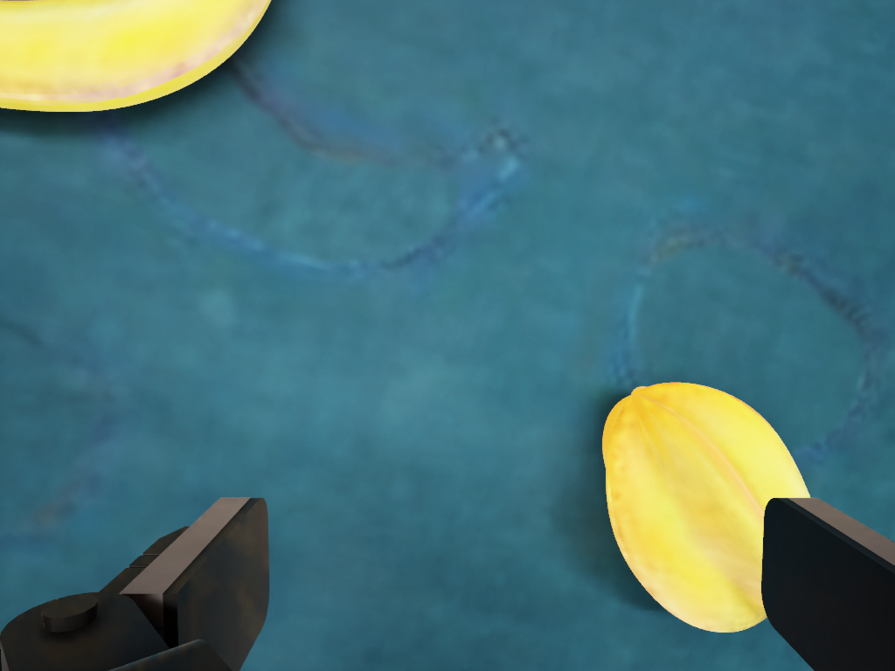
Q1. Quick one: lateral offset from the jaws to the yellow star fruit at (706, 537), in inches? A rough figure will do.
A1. right: 3 inches

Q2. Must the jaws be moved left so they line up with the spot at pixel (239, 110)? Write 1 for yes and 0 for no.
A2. 1

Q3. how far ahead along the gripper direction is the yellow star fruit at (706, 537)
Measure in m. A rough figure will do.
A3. 0.09 metres

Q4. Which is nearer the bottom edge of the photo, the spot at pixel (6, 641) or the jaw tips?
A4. the spot at pixel (6, 641)

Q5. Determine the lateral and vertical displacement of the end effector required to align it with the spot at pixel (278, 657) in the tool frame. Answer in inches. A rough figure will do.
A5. left: 3 inches and down: 4 inches

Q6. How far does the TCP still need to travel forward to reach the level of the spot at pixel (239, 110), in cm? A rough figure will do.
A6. 13 centimetres

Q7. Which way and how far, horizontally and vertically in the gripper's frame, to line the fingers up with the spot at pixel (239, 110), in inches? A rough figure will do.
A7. left: 3 inches and up: 4 inches

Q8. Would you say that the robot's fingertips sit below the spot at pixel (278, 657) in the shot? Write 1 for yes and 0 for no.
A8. 0

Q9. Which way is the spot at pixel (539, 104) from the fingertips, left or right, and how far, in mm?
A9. right: 24 millimetres

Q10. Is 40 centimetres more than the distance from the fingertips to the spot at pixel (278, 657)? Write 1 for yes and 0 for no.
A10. 1

